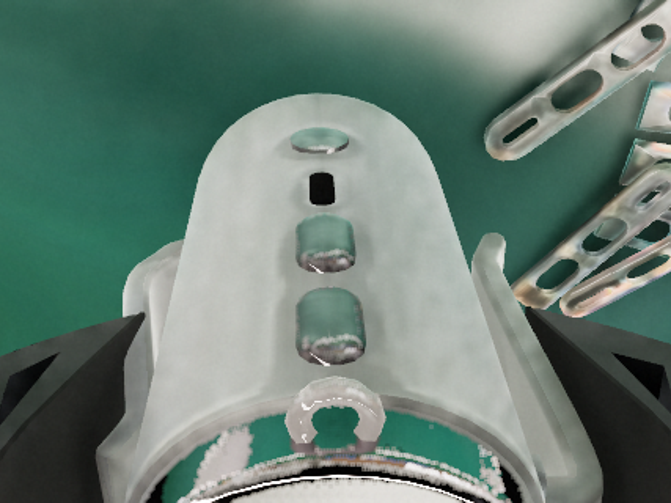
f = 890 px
Input: What is the distance between the camera and the slotted metal strip @ (624, 205)?
Output: 185 mm
Input: What is the distance between the camera and the surface at (506, 134)?
Output: 179 mm
Input: What is the distance between the camera and the surface at (214, 335)?
Output: 82 mm
